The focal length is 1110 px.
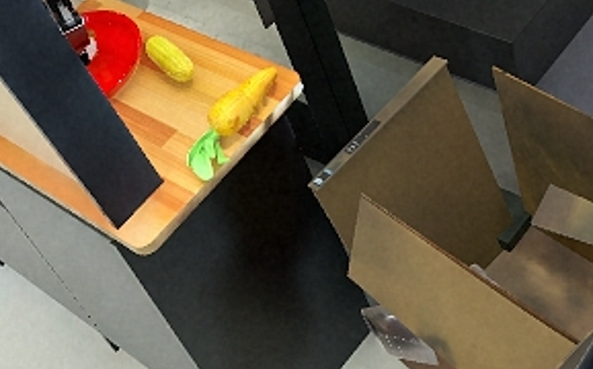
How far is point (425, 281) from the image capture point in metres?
1.388

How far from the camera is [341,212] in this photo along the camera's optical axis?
4.903ft

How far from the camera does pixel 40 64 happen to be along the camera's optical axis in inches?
41.56

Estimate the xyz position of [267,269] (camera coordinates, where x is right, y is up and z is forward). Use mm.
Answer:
(-38, -111, 1467)

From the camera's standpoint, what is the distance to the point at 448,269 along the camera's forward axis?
1.349m

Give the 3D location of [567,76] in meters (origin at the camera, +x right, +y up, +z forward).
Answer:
(0.465, 0.186, 1.928)

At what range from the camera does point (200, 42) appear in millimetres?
1385

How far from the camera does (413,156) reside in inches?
60.87

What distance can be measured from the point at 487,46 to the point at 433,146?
1.203 ft

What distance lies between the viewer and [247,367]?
1.516 meters

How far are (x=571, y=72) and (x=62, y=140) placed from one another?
1.093m

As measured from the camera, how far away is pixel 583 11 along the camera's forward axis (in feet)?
6.439

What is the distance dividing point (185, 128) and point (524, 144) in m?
0.539
